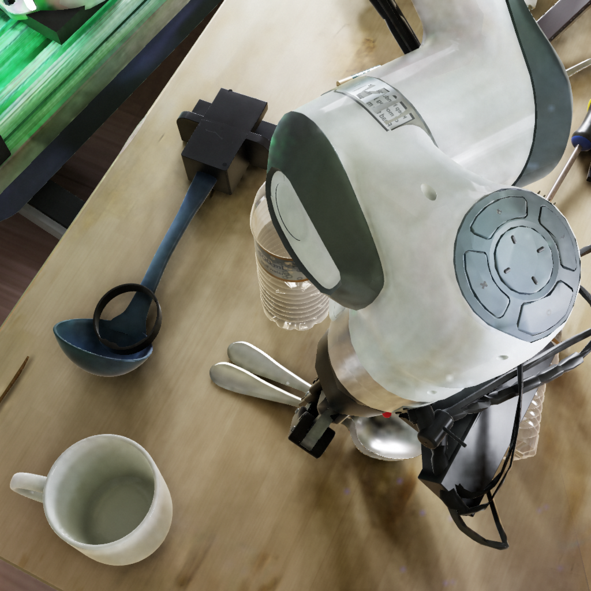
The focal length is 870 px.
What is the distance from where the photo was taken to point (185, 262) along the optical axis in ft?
2.646

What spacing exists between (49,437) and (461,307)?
460mm

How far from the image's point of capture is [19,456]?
2.398ft

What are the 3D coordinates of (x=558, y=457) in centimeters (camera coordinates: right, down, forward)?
(21.6, 13.3, 71.4)

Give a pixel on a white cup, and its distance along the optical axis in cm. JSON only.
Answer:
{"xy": [78, 495], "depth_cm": 68.0}

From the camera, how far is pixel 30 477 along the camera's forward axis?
642mm

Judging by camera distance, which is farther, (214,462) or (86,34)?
(86,34)

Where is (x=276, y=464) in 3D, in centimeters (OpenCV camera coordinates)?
(-1.5, 14.0, 72.0)

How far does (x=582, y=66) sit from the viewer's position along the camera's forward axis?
2.876ft

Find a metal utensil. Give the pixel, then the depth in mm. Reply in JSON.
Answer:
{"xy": [238, 384], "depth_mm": 749}

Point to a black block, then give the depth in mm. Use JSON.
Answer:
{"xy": [214, 153], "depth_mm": 805}

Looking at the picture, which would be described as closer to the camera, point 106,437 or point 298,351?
point 106,437

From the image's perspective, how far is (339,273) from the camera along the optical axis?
0.446 meters

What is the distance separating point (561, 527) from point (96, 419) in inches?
15.41

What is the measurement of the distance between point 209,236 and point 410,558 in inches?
13.40

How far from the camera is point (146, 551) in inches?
25.60

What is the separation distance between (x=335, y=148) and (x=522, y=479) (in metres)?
0.392

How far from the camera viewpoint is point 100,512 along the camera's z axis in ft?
2.292

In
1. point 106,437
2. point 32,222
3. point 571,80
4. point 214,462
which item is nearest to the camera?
point 106,437

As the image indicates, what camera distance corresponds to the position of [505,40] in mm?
465
